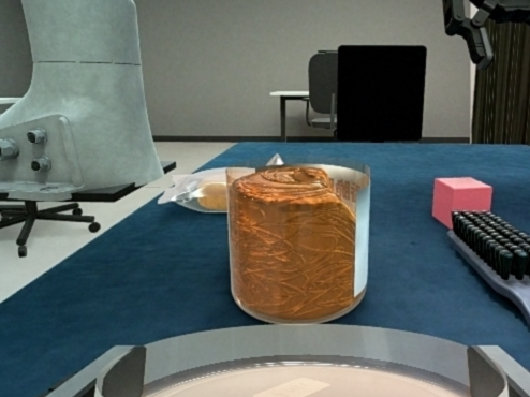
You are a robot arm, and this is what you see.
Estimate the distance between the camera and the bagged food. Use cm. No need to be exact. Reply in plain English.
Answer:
Roughly 36 cm.
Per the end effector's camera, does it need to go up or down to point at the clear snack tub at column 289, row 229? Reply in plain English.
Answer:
Direction: up.
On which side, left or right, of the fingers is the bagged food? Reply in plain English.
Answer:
Confirmed: left.
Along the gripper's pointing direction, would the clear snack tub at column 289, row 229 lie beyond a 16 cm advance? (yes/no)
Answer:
No.
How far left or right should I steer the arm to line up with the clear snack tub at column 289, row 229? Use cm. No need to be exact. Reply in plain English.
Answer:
From here, 1 cm left.
